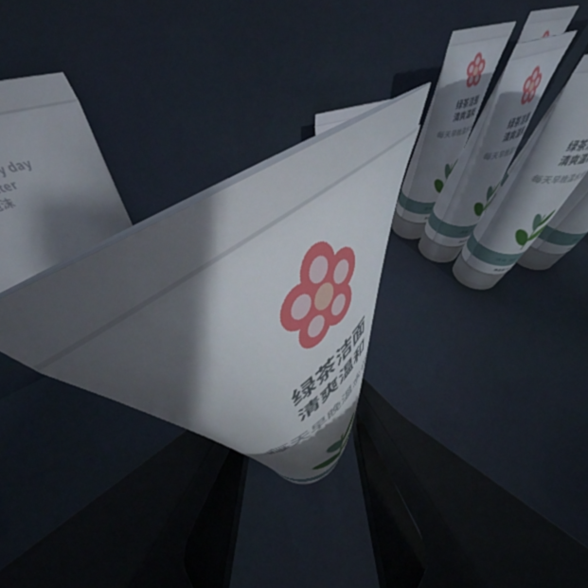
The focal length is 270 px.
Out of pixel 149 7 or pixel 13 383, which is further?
pixel 13 383

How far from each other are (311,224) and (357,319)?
0.026 meters

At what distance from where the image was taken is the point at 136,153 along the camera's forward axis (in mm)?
141

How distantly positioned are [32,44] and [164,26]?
49mm

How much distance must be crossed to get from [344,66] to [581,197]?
191 mm

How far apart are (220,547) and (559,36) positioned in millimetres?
279

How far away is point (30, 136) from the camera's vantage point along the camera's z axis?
0.079 m

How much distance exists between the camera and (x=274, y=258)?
0.107 feet

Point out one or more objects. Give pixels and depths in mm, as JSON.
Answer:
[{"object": "green tea tube", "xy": [238, 266], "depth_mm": 30}]

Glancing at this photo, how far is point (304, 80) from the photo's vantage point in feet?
0.547

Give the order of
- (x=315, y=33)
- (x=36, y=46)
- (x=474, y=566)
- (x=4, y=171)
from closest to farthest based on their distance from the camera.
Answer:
1. (x=474, y=566)
2. (x=4, y=171)
3. (x=36, y=46)
4. (x=315, y=33)

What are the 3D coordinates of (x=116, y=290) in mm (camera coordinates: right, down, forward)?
(-14, 0, 21)

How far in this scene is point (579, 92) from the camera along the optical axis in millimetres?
133

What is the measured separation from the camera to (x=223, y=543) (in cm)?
7.4

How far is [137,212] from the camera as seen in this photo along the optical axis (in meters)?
0.160

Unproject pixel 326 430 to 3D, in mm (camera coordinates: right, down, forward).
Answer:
(8, 34, 68)

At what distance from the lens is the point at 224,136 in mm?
161

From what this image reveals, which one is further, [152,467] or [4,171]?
[4,171]
